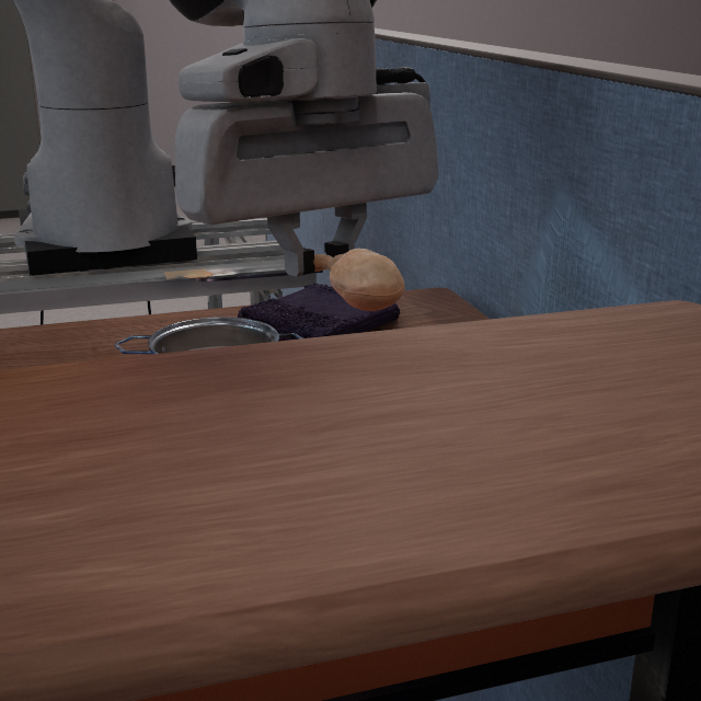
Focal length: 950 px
**What is the distance between the surface at column 347, row 110 and the surface at column 164, row 225, measured point to point? (Unit: centimetres) A rough figure will do.**
42 cm or so.

**Let me know the depth of the surface at column 164, row 225. (Unit: centimetres) A rough figure will do.**
101 cm, roughly.

**Depth of the surface at column 318, row 287 from the viewer? (Unit: centimetres) A rough figure will do.**
I'd estimate 90 cm.

**Which one is less deep in the scene, the surface at column 133, row 67 or the surface at column 347, row 110?**
Going with the surface at column 347, row 110.

